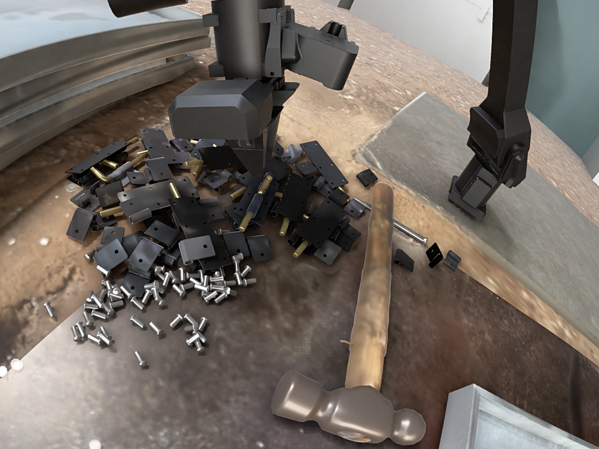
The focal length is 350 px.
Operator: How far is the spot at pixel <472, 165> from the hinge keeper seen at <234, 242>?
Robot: 0.343 m
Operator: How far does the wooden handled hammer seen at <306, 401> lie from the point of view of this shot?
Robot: 0.199 m
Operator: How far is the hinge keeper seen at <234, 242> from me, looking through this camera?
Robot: 0.304 m
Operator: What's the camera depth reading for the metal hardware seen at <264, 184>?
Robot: 0.336 m
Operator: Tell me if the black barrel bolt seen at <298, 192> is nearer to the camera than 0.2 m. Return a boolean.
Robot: false
